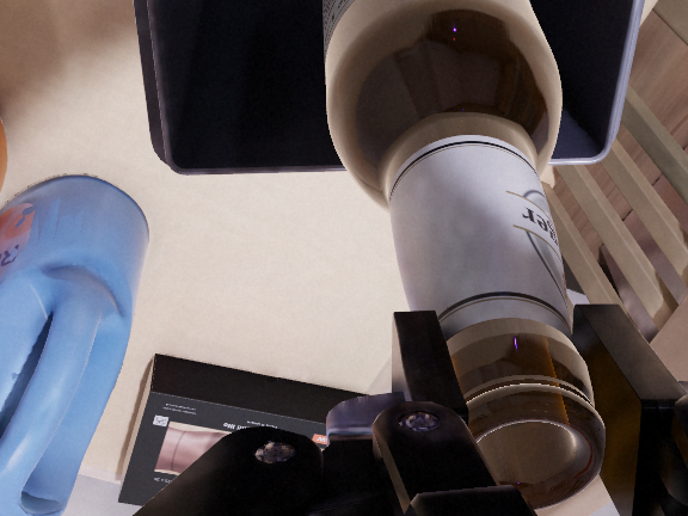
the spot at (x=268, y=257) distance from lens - 770 millimetres
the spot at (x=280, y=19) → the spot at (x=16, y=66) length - 340 millimetres
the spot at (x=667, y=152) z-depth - 815 millimetres
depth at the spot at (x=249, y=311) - 802 millimetres
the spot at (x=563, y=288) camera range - 175 millimetres
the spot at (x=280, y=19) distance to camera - 384 millimetres
